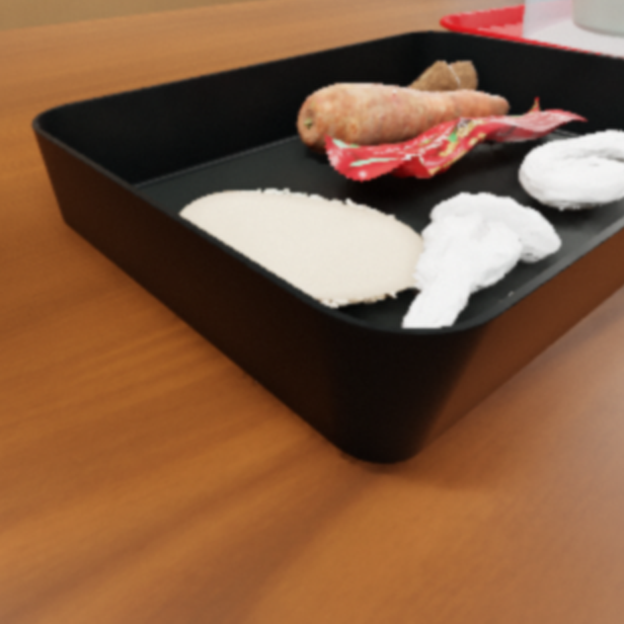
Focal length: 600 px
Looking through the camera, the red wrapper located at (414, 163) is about 23cm away.
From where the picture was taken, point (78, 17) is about 58cm away.
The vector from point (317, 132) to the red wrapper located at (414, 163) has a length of 7cm.
